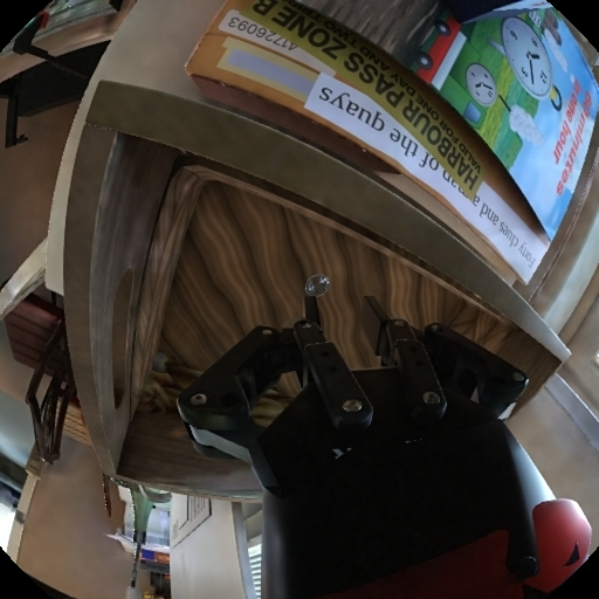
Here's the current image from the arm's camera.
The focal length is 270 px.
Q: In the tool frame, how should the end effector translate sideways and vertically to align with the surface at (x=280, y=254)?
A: It's 38 millimetres left and 30 millimetres up in the gripper's frame.
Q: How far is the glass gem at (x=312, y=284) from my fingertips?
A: The glass gem at (x=312, y=284) is 27 millimetres away.
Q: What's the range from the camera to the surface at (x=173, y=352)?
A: I'd say 203 millimetres.
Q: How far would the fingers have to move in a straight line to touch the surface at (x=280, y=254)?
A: I estimate 54 millimetres.
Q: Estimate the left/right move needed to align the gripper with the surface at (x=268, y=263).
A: Roughly 46 millimetres left.
